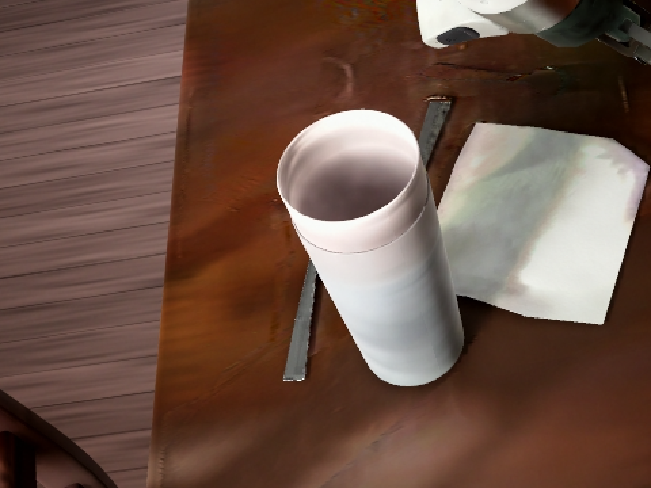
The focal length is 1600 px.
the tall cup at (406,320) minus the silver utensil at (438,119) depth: -0.21 meters
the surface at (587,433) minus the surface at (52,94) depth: -1.46 meters
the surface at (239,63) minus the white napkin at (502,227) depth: 0.18 meters
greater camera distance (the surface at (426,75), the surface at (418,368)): the surface at (426,75)
